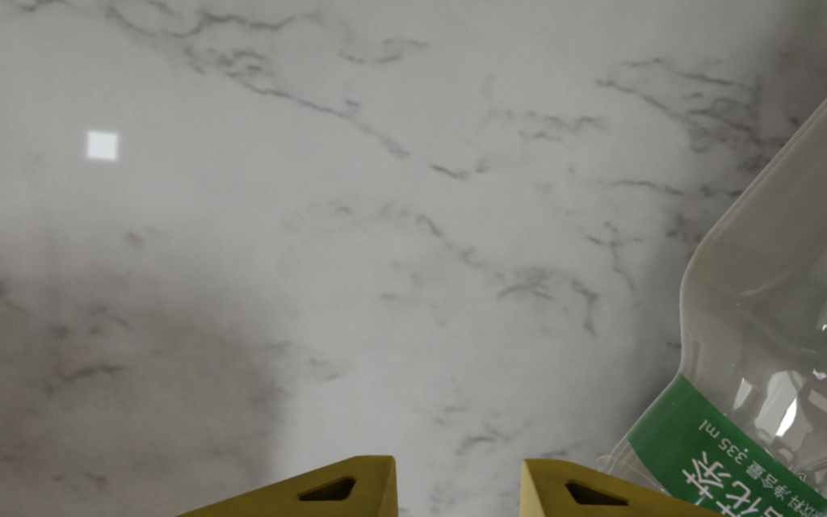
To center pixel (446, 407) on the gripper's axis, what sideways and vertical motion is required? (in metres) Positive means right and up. (-0.001, -0.052)
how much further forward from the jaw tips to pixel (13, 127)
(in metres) 0.094
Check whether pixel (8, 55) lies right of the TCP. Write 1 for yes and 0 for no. 0
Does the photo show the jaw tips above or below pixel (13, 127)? below
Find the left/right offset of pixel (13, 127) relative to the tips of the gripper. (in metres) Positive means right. -0.104
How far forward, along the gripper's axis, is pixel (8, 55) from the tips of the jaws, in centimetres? 9.8
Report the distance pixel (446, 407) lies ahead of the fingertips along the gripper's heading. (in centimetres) 7.8
